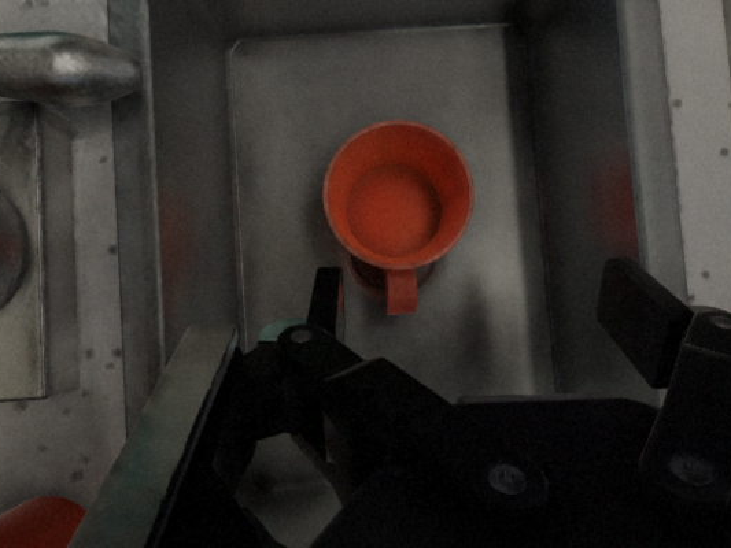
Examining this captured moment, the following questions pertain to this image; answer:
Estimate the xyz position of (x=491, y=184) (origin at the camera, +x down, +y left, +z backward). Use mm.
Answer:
(-41, -58, -242)

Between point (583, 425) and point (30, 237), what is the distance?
156 millimetres

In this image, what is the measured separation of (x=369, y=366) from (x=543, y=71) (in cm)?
19.0

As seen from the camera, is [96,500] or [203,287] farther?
[203,287]

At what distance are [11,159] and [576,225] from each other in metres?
0.199

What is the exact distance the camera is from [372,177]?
240mm

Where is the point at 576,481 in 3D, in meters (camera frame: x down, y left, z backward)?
(0.031, -0.032, -0.078)

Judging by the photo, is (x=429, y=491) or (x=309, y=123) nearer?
(x=429, y=491)

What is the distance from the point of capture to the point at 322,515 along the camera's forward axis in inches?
8.32

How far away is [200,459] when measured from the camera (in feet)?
0.284

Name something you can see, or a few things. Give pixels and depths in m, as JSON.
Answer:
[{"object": "red cup", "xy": [391, 170], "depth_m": 0.240}, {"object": "tap lever", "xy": [114, 76], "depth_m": 0.150}]

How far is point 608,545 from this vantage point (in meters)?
0.068

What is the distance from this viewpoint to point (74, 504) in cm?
16.7

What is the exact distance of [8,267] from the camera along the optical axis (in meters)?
0.146

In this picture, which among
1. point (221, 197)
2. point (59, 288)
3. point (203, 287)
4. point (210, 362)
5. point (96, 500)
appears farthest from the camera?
point (221, 197)

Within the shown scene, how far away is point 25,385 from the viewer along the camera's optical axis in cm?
15.5

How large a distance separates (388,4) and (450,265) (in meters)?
0.118

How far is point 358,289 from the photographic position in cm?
24.0
